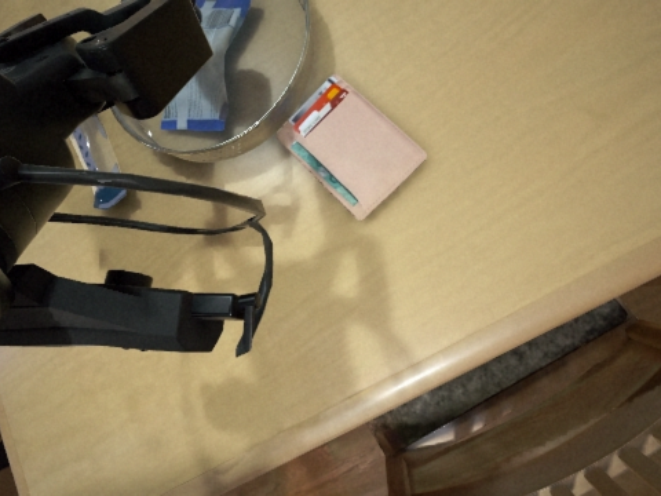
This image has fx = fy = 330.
distance camera the spot at pixel column 541, row 61
1: 26.0 cm 2: 49.2 cm
Answer: 1
Give an estimate of the distance between the spot at pixel column 541, row 61 and the spot at pixel column 592, row 339.
1: 96.6 cm 2: 22.2 cm 3: 46.3 cm
Answer: 3
Give me the range from the camera to the pink wallet at column 358, row 146.
1: 15.4 cm 2: 26.8 cm
Answer: 2
Measure the spot at pixel column 99, row 39 to the spot at pixel column 207, row 248, straight line.
1: 30.5 cm 2: 20.5 cm
Answer: 2
Camera-to-spot at pixel column 99, row 39 range?
1: 11.0 cm 2: 5.3 cm
Answer: 1
the depth at the spot at pixel column 592, row 339?
1: 112.3 cm 2: 52.7 cm
Answer: 2
Give the depth of the spot at pixel column 506, row 76 relative to the camera.
1: 26.4 cm 2: 48.8 cm
Answer: 1
The spot at pixel column 207, row 248 is how far from the camera?
1: 13.0 cm 2: 19.7 cm 3: 29.8 cm 4: 45.1 cm
Answer: 3
